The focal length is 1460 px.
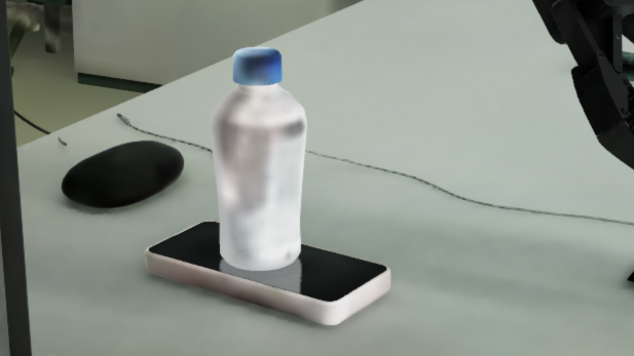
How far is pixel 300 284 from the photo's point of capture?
968 mm

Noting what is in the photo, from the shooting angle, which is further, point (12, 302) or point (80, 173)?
point (80, 173)

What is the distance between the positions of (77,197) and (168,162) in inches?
3.38

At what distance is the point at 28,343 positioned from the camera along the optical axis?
583mm

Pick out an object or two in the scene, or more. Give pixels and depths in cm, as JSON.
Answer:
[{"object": "black mouse", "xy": [115, 188], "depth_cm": 114.1}, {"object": "phone", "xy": [337, 294], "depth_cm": 95.2}, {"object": "water bottle", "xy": [253, 219], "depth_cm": 97.2}]

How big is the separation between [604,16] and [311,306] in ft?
0.92

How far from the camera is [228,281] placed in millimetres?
983

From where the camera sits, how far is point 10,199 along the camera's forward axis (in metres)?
0.56

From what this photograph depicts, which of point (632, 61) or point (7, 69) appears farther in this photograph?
point (632, 61)

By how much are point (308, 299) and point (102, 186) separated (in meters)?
0.26

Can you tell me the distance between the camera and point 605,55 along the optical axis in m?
0.99

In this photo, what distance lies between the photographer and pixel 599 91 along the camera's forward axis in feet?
3.17

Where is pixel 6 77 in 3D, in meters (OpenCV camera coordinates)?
(-0.115, -0.037, 0.544)

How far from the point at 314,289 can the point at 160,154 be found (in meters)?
0.28

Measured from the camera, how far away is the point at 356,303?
37.77 inches

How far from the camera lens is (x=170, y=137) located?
51.43 inches

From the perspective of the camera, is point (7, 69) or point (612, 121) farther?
point (612, 121)

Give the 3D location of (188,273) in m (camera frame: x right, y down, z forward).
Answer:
(-0.088, 0.065, 1.002)
